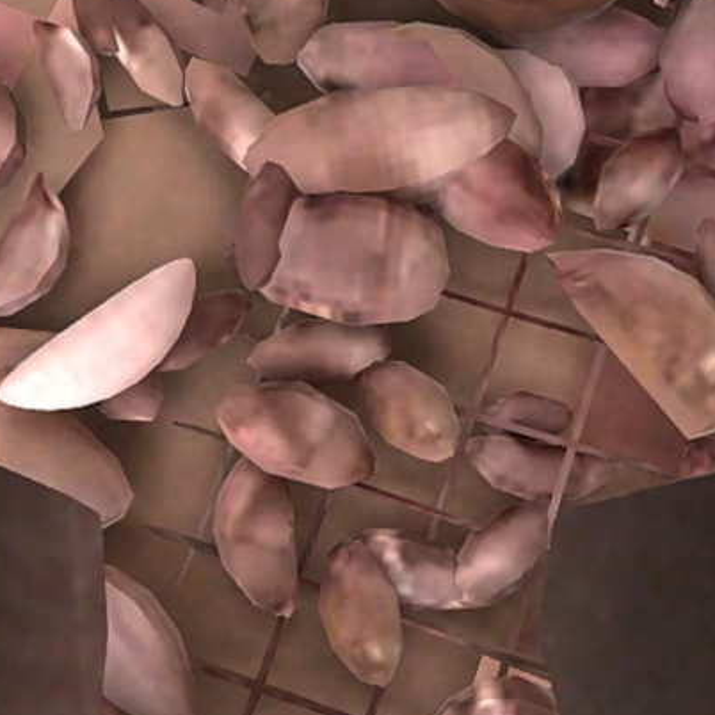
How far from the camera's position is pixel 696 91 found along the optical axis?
0.504ft

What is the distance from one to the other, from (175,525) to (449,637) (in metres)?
0.032

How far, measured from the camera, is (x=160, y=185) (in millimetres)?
156

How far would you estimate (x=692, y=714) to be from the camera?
0.229 feet

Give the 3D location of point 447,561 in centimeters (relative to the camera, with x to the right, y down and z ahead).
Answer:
(1.0, 2.2, 14.8)

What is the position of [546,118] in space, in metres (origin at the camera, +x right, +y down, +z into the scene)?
(0.021, -0.027, 0.154)

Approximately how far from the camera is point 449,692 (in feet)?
0.489

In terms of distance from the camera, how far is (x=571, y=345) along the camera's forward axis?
0.521ft

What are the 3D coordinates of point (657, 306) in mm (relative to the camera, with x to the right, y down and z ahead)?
(31, -5, 144)

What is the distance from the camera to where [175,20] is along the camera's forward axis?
0.523ft

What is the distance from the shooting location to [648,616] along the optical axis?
7.5cm

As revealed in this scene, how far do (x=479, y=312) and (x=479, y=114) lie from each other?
0.024 meters

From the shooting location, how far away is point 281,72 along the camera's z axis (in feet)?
0.529

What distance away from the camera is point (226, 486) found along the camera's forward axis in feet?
0.474

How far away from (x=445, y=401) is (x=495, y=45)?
0.137 feet
